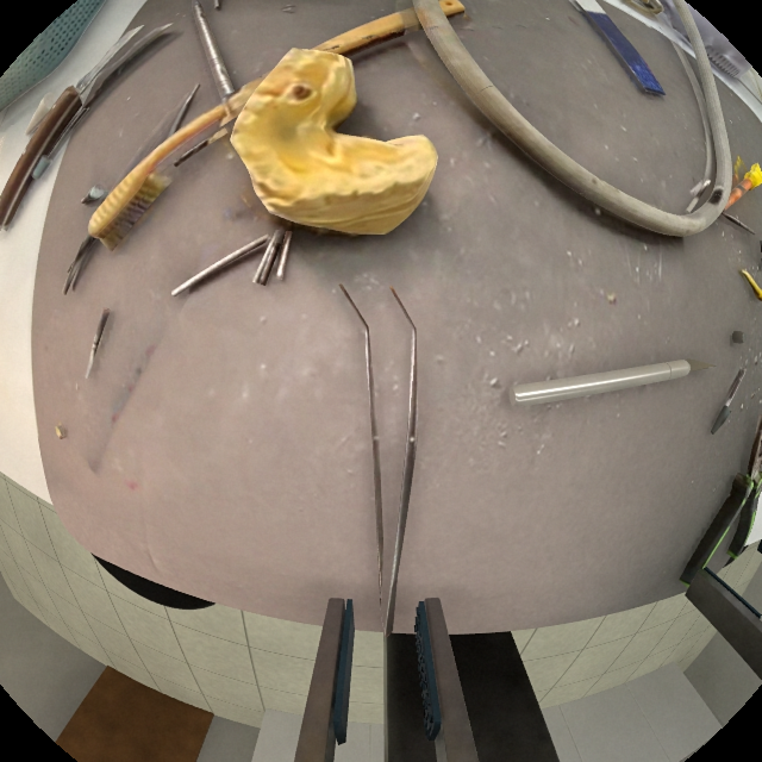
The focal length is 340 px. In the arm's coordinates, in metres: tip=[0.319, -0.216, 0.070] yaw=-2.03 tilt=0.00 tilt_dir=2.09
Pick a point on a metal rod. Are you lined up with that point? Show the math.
Metal rod: at (222, 83)
Going straight down, the gripper lands at: (384, 587)
Offset right in the image ~ -0.064 m
Offset up in the image ~ 0.208 m
Image right, in the arm's axes = (cos(yaw), sin(yaw)) = (cos(-2.03), sin(-2.03)) = (-0.443, -0.896)
Image up, in the arm's axes = (-sin(yaw), cos(yaw)) = (0.896, -0.443)
Move = offset right * image right + offset up * image up = -0.064 * (-0.443, -0.896) + 0.208 * (0.896, -0.443) = (0.215, -0.035) m
Target = tip + move = (0.319, -0.216) + (0.215, -0.035) = (0.534, -0.251) m
Distance to move = sqrt(0.215**2 + (-0.035)**2) = 0.218 m
Lined up (within 0.02 m)? 0.218 >= 0.02, so no
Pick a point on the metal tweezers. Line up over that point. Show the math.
Metal tweezers: at (413, 412)
Going straight down, the gripper lands at: (384, 587)
Offset right in the image ~ 0.010 m
Offset up in the image ~ 0.080 m
Image right, in the arm's axes = (cos(yaw), sin(yaw)) = (cos(-2.03), sin(-2.03)) = (-0.443, -0.896)
Image up, in the arm's axes = (-sin(yaw), cos(yaw)) = (0.896, -0.443)
Move = offset right * image right + offset up * image up = 0.010 * (-0.443, -0.896) + 0.080 * (0.896, -0.443) = (0.067, -0.044) m
Target = tip + move = (0.319, -0.216) + (0.067, -0.044) = (0.386, -0.260) m
Distance to move = sqrt(0.067**2 + (-0.044)**2) = 0.080 m
Lined up before moving (within 0.02 m)? 0.080 >= 0.02, so no
